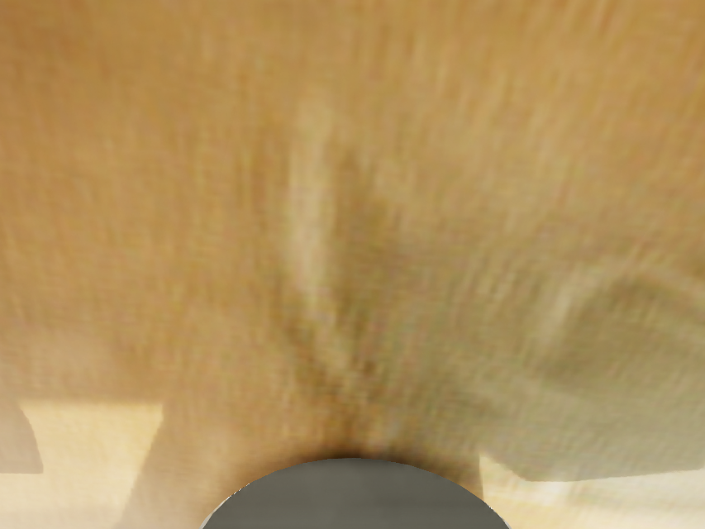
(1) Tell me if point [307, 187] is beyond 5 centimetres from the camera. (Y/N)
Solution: Y
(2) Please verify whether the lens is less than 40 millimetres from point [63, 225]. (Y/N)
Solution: N
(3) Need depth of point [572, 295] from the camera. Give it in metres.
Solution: 0.083 metres from the camera.
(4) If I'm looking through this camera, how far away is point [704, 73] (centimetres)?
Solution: The camera is 6.6 centimetres from point [704, 73].
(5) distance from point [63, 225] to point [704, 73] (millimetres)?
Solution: I'd say 58 millimetres.
